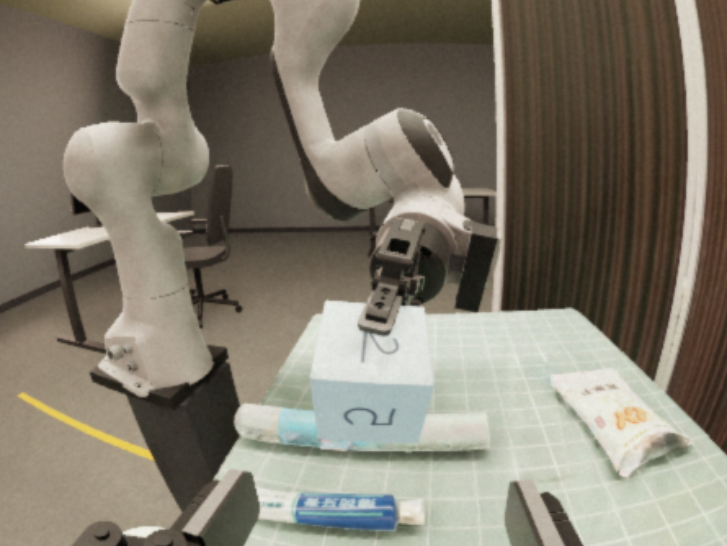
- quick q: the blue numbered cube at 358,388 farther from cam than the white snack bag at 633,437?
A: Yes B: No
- B
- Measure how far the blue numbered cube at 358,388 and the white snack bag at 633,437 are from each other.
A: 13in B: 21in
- A
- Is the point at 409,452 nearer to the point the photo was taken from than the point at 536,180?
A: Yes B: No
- A
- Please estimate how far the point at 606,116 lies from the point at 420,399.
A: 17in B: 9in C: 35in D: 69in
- C
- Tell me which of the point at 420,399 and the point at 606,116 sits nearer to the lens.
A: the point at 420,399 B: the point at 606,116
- A
